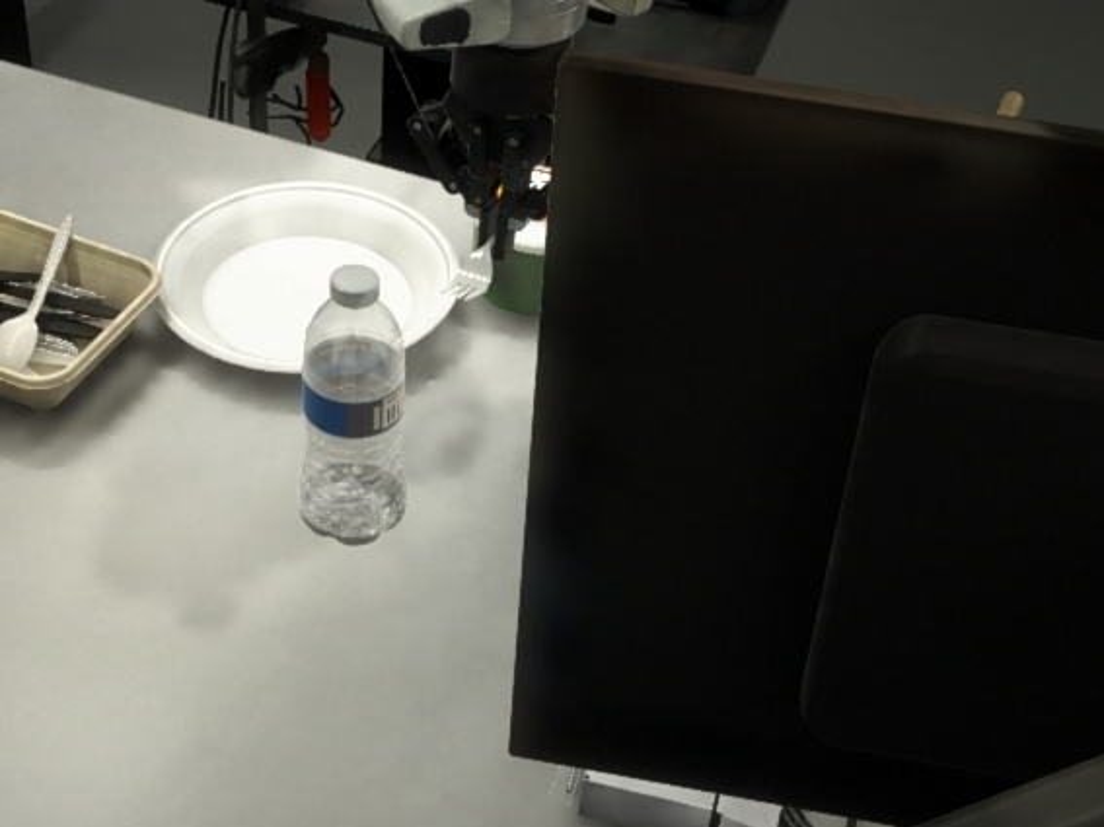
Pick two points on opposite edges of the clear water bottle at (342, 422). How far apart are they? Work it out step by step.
Actual size: about 5.9 cm
Edges: (304, 421), (400, 424)
Size in pixels = sqrt((400 - 304)^2 + (424 - 421)^2) = 96 px
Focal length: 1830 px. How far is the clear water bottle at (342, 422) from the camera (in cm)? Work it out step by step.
Depth = focal length * actual size / size in pixels = 1830 * 5.9 / 96 = 112.5 cm
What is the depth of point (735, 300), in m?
0.696
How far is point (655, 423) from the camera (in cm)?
73.9
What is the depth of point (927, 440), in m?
0.687
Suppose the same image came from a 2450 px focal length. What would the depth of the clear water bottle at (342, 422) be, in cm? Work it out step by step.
Depth = focal length * actual size / size in pixels = 2450 * 5.9 / 96 = 150.6 cm
